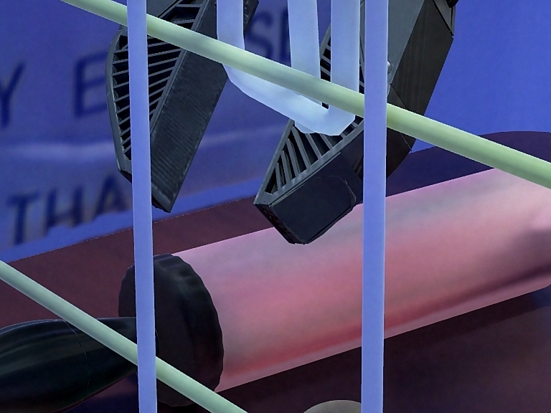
1. Length of the straight line joining the point at (458, 145) and the point at (142, 6), in centimetres? A rough figure will do.
around 6 centimetres
2. What is the depth value of the white wire grid display rack seen at (281, 94), in centimetres? A rough figure will do.
around 25 centimetres
3. Tell me the distance from the viewpoint to the point at (405, 118). Give it in centimetres. A rough figure will do.
around 22 centimetres
4. How far does the point at (420, 195) lie from the point of view of this shot, in centimetres? A rough figure will do.
around 72 centimetres
5. Please identify which of the point at (328, 113) and the point at (315, 310) is nearest the camera.
the point at (328, 113)
6. Which object lies further away from the lens, the point at (458, 145) or the point at (142, 6)?
the point at (142, 6)
